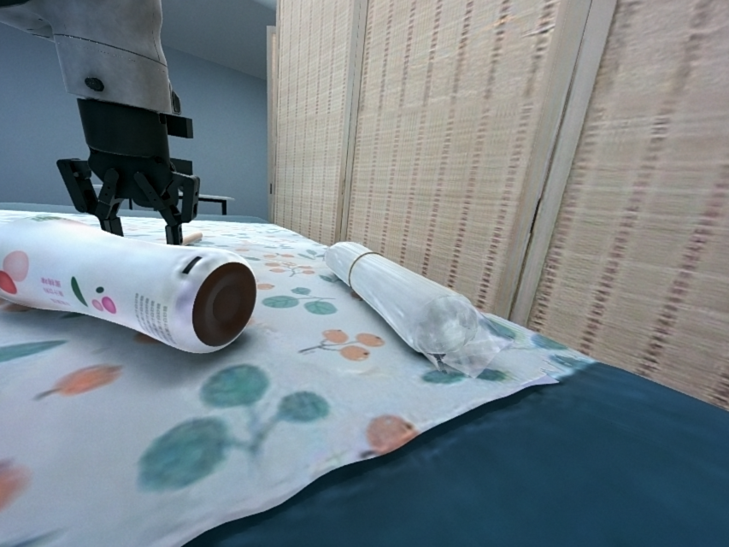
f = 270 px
From the camera's viewpoint, the closer of the white bottle located at 31,274 and the point at 85,105 is the white bottle located at 31,274.
Of the point at 673,500 and the point at 107,102, the more distant from the viewpoint is the point at 107,102.
The 3D distance between the point at 134,48 and the white bottle located at 31,274 comes to 23.6 cm.
The z-distance from the camera to the point at 574,260 is 40.9 cm.
Between the point at 353,57 and the point at 134,48, the one closer to the camera is the point at 134,48.
